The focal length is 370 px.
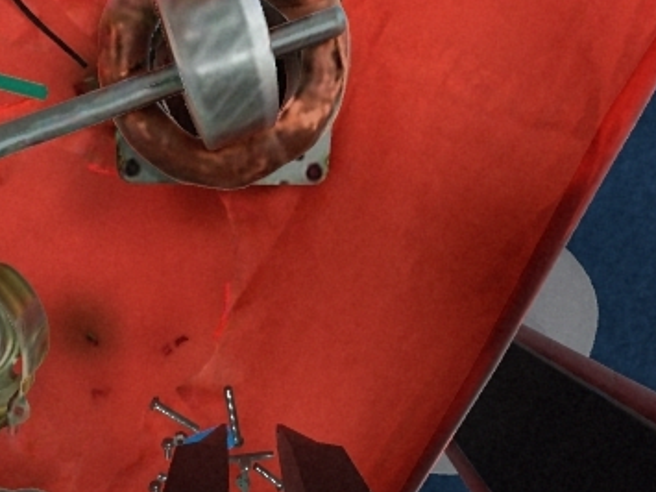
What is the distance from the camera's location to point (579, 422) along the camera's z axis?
0.445m

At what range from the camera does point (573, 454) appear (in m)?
0.432

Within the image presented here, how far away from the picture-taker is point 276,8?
0.358 ft

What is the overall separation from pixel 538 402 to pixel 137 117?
51.7 cm

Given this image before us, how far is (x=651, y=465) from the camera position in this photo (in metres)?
0.377

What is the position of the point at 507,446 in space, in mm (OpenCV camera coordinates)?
(170, 218, 495)

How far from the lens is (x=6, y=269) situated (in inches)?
4.64

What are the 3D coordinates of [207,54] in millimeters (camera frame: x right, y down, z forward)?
(-29, -43, 75)

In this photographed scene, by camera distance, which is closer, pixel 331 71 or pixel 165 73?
pixel 165 73

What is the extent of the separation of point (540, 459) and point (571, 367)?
105 mm

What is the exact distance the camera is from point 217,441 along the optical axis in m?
0.090

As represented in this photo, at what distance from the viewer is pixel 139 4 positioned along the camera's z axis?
0.089m

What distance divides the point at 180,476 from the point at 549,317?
2.836 feet

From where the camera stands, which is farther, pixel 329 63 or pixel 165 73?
pixel 329 63

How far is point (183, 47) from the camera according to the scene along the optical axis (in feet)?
0.237

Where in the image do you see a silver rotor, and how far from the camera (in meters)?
(228, 100), 0.082 meters

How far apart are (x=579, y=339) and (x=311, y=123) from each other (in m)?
0.895
